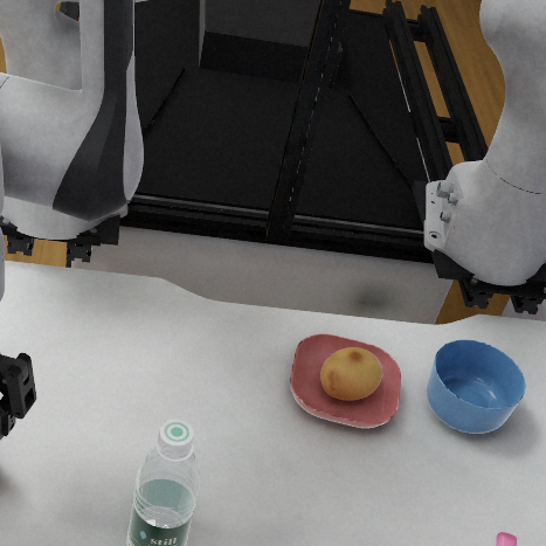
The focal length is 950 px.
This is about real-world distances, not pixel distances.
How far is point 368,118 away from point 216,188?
35.9 centimetres

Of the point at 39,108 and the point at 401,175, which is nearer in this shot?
the point at 39,108

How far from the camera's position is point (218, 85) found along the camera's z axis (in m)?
1.578

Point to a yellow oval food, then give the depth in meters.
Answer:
[359,377], 1.079 meters

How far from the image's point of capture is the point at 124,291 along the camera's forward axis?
118.4 cm

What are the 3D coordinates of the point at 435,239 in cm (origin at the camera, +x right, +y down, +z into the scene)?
(22.2, -4.6, 130.0)

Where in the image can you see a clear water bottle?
[171,510]

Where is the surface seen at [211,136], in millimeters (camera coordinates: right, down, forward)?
(-94, -207, 1462)

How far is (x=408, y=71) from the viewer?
1.695 metres

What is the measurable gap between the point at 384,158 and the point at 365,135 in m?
0.065

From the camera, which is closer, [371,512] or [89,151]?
[89,151]

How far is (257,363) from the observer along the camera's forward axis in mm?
1135

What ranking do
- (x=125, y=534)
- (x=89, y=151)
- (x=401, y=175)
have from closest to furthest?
(x=89, y=151) → (x=125, y=534) → (x=401, y=175)

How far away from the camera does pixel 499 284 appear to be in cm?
126.4

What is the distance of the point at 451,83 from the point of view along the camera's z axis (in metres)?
1.694

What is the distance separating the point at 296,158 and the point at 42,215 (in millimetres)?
326

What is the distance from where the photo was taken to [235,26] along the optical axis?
159.4 cm

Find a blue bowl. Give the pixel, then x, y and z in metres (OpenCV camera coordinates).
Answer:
[477,392], at (0.254, 0.148, 1.164)

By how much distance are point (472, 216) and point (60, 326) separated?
0.544 m

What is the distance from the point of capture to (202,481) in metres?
0.987
